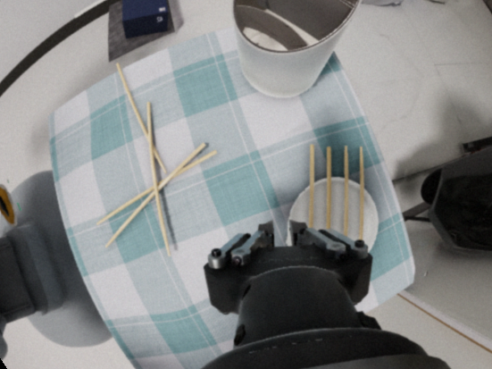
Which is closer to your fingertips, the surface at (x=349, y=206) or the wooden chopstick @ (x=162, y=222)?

the surface at (x=349, y=206)

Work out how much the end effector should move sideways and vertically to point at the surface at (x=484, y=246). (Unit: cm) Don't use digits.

thirty-five centimetres to the right, eight centimetres down

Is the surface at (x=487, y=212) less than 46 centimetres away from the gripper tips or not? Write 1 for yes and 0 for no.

1

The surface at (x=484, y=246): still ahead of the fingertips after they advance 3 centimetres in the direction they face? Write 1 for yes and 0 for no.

0

